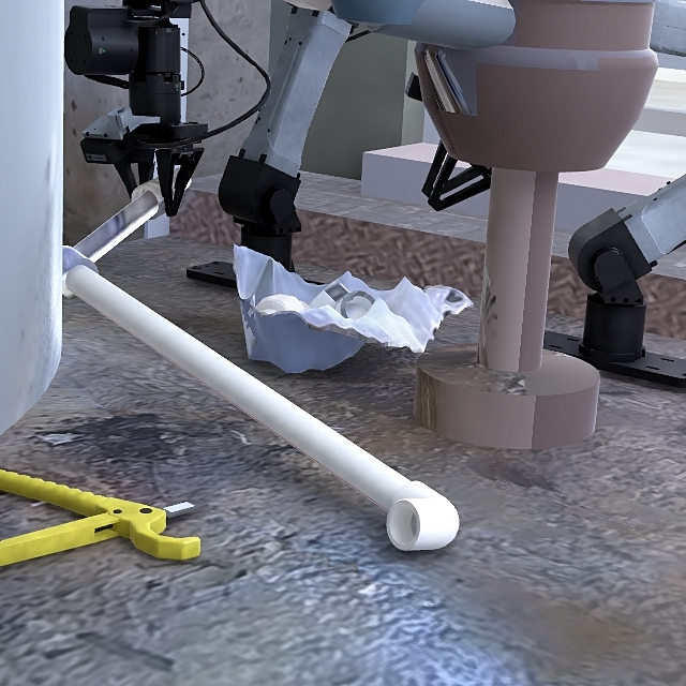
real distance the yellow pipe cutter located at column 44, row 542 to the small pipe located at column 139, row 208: 0.66 m
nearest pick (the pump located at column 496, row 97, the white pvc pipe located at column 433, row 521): the white pvc pipe
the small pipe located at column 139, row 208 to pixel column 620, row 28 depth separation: 0.41 m
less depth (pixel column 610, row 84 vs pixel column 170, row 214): pixel column 610, row 84
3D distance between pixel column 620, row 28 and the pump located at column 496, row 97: 0.12 m
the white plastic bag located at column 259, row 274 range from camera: 1.63 m
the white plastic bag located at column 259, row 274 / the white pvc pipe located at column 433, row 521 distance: 0.59 m
